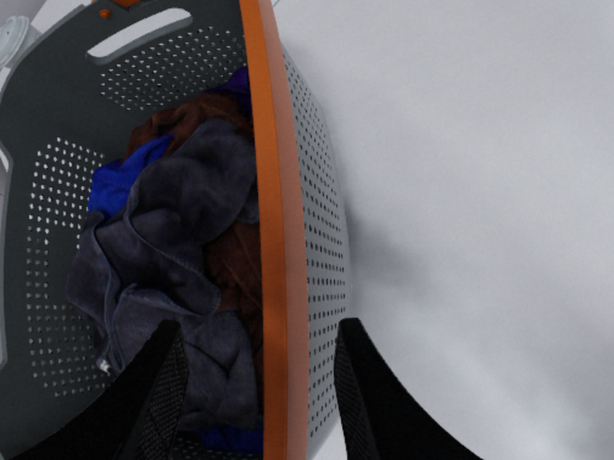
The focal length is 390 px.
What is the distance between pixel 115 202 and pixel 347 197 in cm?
20.8

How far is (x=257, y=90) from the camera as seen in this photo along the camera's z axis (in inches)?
6.47

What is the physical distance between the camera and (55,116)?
0.313 metres

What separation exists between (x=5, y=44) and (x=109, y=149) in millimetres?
293

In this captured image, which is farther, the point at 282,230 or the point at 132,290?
the point at 132,290

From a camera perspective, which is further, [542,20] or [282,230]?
[542,20]

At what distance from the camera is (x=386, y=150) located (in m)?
0.342

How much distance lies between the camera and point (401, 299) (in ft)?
1.049

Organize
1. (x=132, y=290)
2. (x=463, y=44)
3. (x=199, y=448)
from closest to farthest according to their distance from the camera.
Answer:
(x=132, y=290) < (x=199, y=448) < (x=463, y=44)

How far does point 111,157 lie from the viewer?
0.390 m

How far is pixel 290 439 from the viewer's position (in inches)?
5.59

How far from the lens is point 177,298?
0.894 ft

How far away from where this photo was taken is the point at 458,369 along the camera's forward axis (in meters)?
0.295

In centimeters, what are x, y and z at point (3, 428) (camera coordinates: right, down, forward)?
(-23.7, 16.0, 21.4)

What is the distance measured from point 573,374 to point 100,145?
507 millimetres

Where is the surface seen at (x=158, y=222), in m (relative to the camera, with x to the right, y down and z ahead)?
(-0.107, -0.006, 0.270)

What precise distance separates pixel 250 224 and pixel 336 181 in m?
0.091
